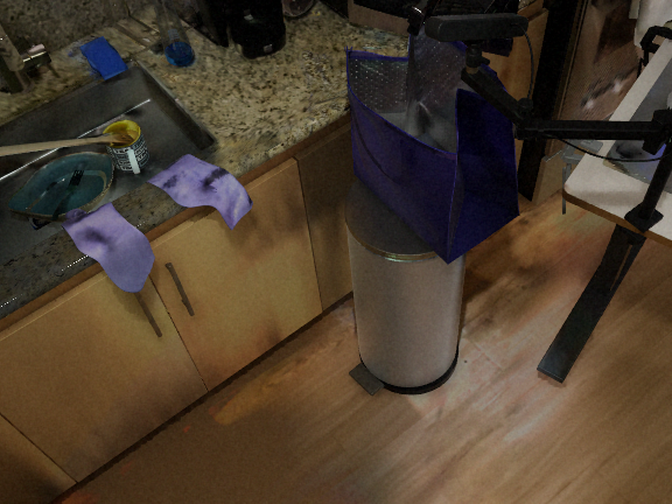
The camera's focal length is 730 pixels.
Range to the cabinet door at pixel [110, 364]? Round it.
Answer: about 1.7 m
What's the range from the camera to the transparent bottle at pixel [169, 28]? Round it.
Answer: about 1.6 m
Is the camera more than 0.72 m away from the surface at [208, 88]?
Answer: yes
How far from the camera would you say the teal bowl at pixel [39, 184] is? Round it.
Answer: about 1.6 m
